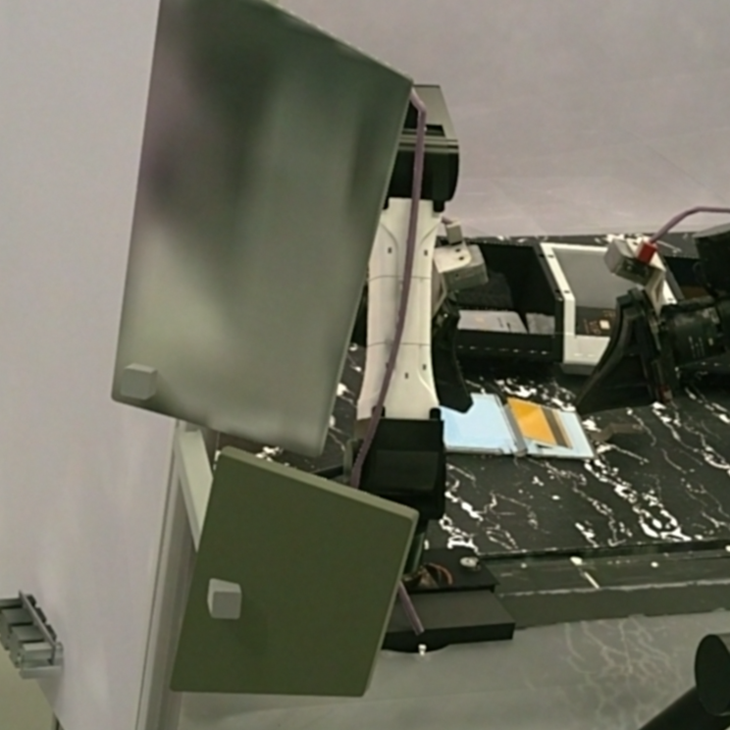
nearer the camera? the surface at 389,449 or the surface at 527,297 The surface at 389,449, by the look of it.
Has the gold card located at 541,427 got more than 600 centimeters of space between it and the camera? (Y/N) N
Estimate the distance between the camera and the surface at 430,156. Looks like 334 centimeters.
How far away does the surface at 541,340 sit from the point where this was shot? Roughly 383 centimeters.
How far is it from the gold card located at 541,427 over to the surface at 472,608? approx 41 centimeters
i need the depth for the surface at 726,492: The camera is 367 centimeters from the surface at 726,492.
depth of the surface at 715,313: 368 centimeters from the camera.
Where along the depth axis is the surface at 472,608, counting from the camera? The camera is 335 centimeters from the surface at 472,608.
